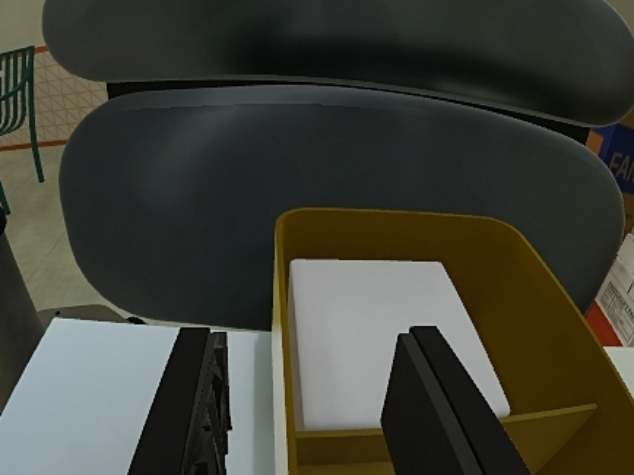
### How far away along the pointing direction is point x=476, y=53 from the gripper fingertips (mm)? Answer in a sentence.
Along where the gripper points, the separation between its tips and point x=476, y=53 is 362 millimeters.

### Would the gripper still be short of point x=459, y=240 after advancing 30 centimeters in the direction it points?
no

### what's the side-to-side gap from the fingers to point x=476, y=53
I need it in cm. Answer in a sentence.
The lateral shift required before the jaws line up with point x=476, y=53 is 21.7 centimeters to the right.

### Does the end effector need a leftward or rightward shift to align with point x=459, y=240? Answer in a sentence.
Relative to the end effector, point x=459, y=240 falls on the right.

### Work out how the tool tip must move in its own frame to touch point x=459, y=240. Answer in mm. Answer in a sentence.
The fingertips will meet point x=459, y=240 after a gripper-frame move of 100 millimeters to the right, 11 millimeters down and 134 millimeters forward.

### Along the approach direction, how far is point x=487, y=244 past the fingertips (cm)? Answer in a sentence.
Along the tool axis, point x=487, y=244 sits beyond the tool tip by 13.3 centimeters.

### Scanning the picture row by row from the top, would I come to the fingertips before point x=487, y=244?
No.

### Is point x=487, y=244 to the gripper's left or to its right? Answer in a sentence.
Relative to the gripper, point x=487, y=244 is on the right.

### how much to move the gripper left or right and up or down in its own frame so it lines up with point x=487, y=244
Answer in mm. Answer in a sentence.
The alignment correction needed for point x=487, y=244 in the gripper frame is 119 millimeters to the right and 12 millimeters down.

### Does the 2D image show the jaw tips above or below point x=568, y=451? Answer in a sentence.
The jaw tips appear above point x=568, y=451 in the 2D image.

